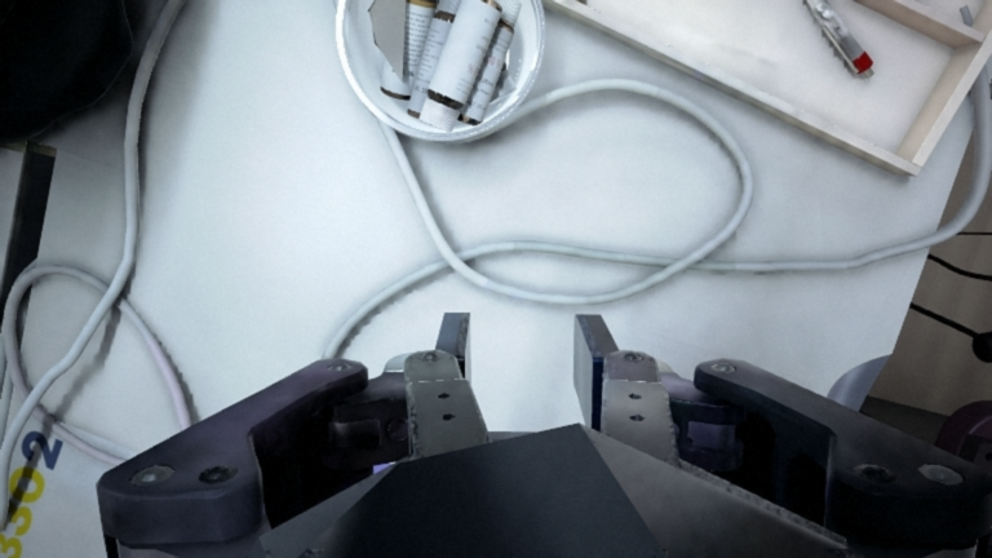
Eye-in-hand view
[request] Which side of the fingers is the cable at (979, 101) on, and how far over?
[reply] Right by 0.312 m
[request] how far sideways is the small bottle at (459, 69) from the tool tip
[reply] Left by 0.029 m
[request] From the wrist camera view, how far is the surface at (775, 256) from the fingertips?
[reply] ~0.340 m
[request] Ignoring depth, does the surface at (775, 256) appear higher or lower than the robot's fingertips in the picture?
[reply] Higher
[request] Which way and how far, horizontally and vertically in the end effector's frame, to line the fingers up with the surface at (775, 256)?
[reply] Right by 0.187 m, down by 0.033 m
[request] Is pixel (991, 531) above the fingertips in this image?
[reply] No
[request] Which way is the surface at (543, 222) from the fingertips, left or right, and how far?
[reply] Right by 0.025 m
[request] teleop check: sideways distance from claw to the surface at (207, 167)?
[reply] Left by 0.203 m
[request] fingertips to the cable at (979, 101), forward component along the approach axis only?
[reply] ~0.283 m
